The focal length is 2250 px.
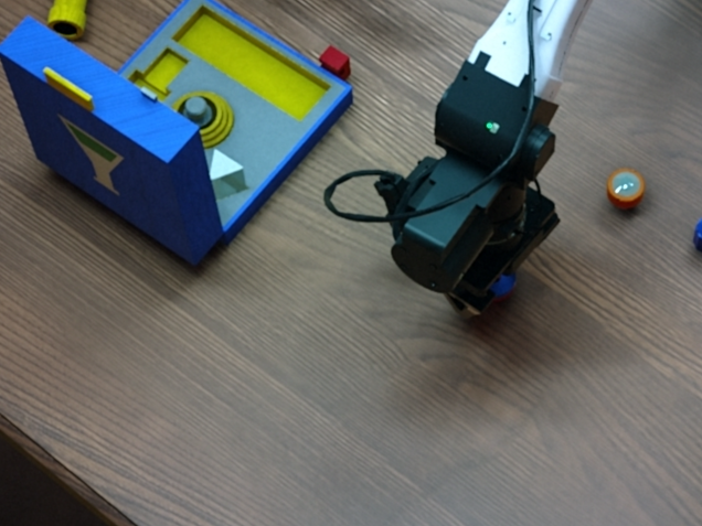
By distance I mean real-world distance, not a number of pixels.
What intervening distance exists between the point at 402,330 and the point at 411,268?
0.19 metres

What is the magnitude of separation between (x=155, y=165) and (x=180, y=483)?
0.27 meters

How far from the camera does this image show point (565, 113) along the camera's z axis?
1993mm

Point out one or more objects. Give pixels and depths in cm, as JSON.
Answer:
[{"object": "short orange cylinder", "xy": [621, 181], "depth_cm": 192.3}, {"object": "stepped yellow ring", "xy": [229, 120], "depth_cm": 196.9}, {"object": "blue hinged box", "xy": [146, 163], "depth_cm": 178.5}, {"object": "prism", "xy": [233, 179], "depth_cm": 192.2}]

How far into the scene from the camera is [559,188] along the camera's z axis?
6.426ft

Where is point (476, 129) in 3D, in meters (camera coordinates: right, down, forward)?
(0.092, -0.098, 1.656)

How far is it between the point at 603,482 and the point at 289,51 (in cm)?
48.3

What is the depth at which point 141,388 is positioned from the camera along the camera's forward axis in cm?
188.9

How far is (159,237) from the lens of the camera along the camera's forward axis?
1914 millimetres

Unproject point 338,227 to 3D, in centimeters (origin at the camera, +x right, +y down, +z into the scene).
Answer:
(-1.1, -3.1, 195.1)

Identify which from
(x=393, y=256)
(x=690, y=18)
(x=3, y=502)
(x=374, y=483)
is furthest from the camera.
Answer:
(x=3, y=502)

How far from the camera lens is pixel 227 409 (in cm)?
187.7

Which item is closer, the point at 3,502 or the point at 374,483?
the point at 374,483

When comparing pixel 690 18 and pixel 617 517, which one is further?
pixel 690 18

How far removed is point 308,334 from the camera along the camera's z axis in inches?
75.01

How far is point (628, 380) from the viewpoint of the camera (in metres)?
1.87

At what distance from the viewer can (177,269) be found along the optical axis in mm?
1940

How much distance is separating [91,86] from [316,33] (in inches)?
12.59
